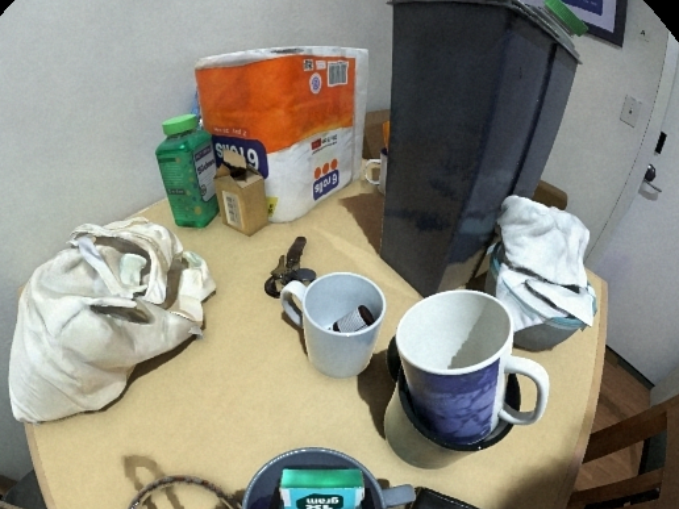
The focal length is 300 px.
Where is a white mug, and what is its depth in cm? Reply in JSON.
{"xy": [342, 354], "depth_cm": 26.2}
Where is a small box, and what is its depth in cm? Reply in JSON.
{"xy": [337, 499], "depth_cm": 12.9}
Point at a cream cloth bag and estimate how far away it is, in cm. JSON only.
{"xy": [76, 330], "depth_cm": 19.7}
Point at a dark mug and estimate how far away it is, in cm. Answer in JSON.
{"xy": [425, 451], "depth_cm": 19.4}
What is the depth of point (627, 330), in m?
1.05
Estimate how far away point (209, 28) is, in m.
0.43
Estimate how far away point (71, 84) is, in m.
0.30
